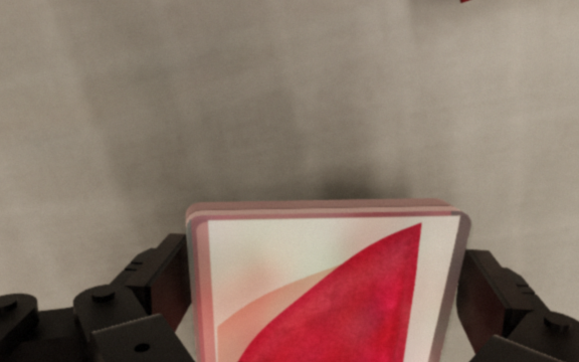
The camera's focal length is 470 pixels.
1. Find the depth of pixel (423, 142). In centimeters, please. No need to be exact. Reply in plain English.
The camera sees pixel (423, 142) at a depth of 18 cm.
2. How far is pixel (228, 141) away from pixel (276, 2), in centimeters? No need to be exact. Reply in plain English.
The distance from pixel (228, 141) to pixel (276, 2) is 5 cm.
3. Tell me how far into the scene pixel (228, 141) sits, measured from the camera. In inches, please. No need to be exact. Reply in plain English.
Pixel (228, 141) lies at roughly 7 in from the camera.
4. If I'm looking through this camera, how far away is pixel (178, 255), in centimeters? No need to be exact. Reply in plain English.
In this image, the depth of pixel (178, 255) is roughly 13 cm.
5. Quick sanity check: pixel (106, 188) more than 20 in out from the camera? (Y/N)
N
